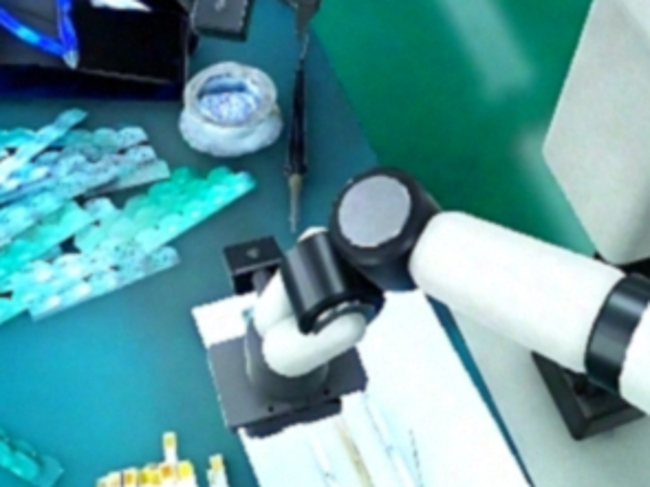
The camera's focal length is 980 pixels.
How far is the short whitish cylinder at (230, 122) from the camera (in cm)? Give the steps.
True size ≈ 10.3 cm
Edges: (230, 62), (230, 158)
Size in the image = 158 - 62 = 96 px
Depth = focal length · true size / size in the image = 980 · 10.3 / 96 = 105.1 cm
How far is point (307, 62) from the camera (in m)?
1.086
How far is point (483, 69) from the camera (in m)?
2.177
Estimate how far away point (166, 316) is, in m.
0.870
